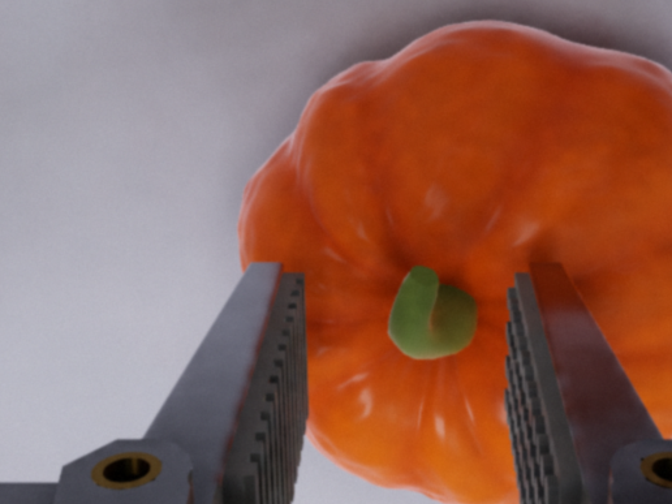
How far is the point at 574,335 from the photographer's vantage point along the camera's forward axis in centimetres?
13.5

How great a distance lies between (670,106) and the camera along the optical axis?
16.5 centimetres

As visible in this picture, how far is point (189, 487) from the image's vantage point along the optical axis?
0.324 feet

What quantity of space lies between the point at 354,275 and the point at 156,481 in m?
0.08

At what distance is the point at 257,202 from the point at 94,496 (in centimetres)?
8.7

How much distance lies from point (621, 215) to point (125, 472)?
86mm

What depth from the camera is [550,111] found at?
162 millimetres

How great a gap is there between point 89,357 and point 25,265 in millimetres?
24

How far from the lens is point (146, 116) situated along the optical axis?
219 millimetres

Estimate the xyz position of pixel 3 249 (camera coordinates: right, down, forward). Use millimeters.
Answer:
(-67, -1, 238)

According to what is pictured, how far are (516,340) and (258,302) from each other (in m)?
0.03

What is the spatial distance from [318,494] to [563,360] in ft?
0.43

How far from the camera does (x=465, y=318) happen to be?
0.17 m

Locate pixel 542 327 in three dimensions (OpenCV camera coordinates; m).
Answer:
(0.025, 0.009, 0.140)

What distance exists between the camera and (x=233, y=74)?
0.21 metres

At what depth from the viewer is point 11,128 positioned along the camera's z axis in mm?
226

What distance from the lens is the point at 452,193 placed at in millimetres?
162

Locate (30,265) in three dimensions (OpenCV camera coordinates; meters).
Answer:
(-0.062, 0.002, 0.239)
